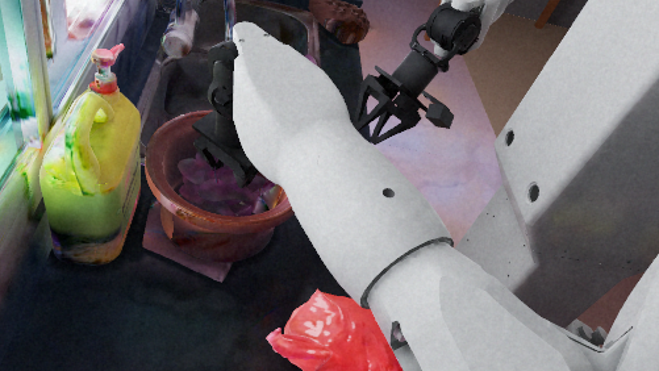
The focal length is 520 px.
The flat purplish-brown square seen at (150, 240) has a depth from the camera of 32.9 in.
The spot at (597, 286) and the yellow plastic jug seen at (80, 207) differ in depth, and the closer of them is the yellow plastic jug seen at (80, 207).
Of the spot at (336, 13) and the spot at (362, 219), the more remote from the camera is the spot at (336, 13).
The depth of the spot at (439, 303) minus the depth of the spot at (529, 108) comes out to -16.5 in.
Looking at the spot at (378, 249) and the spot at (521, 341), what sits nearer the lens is the spot at (521, 341).
